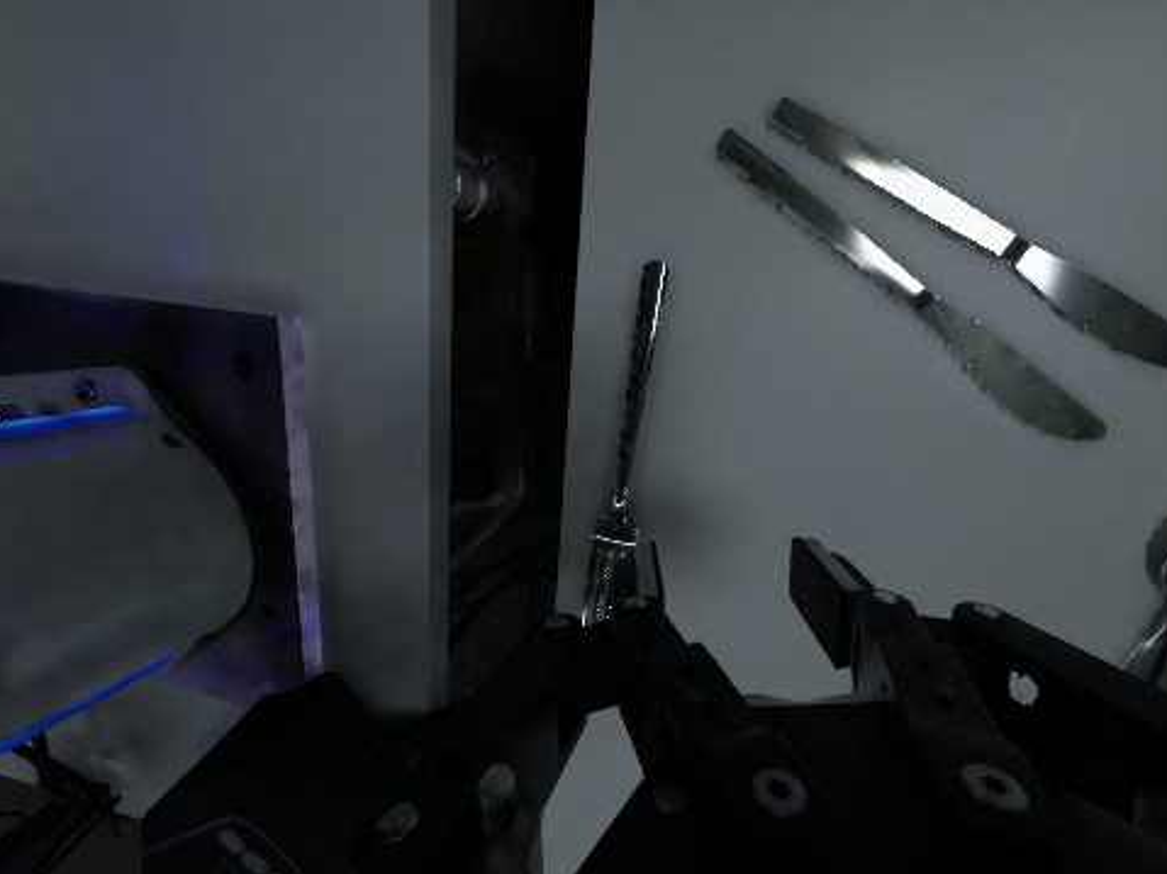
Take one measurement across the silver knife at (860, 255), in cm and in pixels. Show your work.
Actual size ≈ 21.3 cm
Endpoints: (718, 139), (1086, 440)
Apparent size = sqrt((1086 - 718)^2 + (440 - 139)^2) = 475 px
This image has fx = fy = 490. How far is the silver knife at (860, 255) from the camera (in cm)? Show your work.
Distance from the camera = focal length * actual size / apparent size = 490 * 21.3 / 475 = 22.0 cm
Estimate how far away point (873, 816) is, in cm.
6.4
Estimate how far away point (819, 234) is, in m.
0.218
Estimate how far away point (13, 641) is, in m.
0.188
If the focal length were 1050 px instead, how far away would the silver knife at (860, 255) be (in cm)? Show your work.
Distance from the camera = focal length * actual size / apparent size = 1050 * 21.3 / 475 = 47.1 cm
